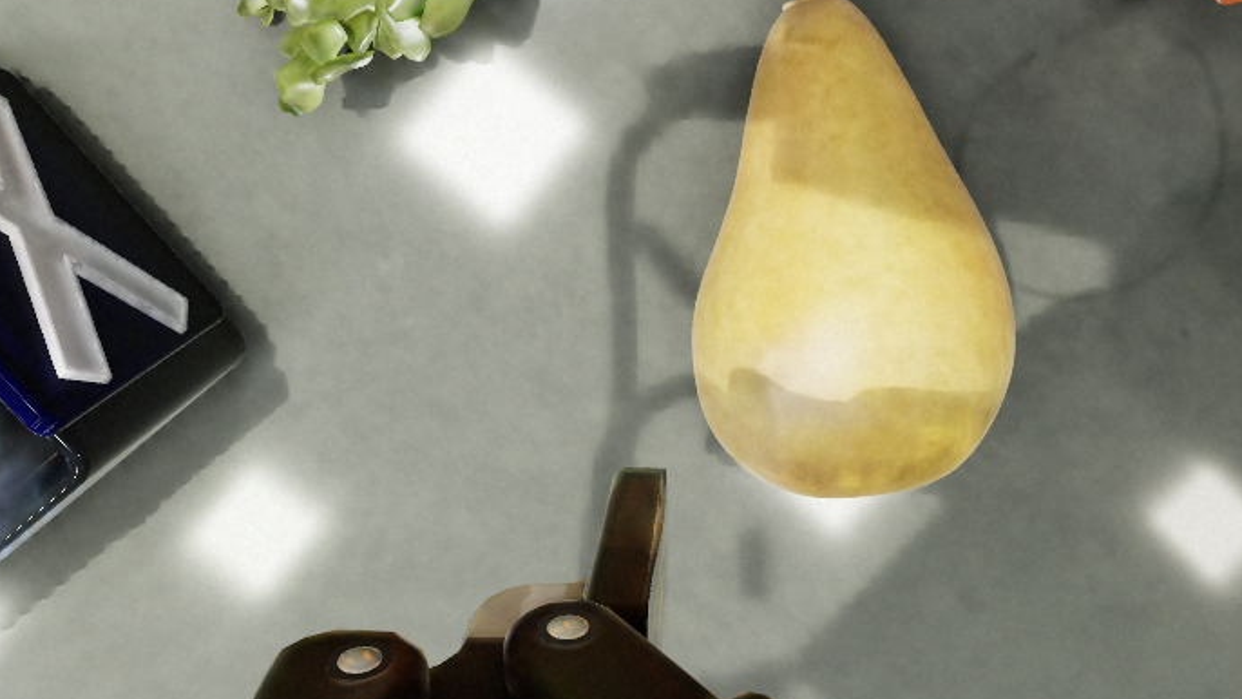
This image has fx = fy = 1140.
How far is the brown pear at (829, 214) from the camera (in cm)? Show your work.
Actual size ≈ 5.3 cm
Endpoints: (731, 192), (997, 252)
Size in pixels = √((997 − 731)² + (252 − 192)²) = 273 px
Distance from the camera = focal length × actual size ÷ size in pixels = 1140 × 5.3 ÷ 273 = 22.1 cm
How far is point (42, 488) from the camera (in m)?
0.21
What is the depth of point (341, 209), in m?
0.27
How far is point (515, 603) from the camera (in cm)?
12.1
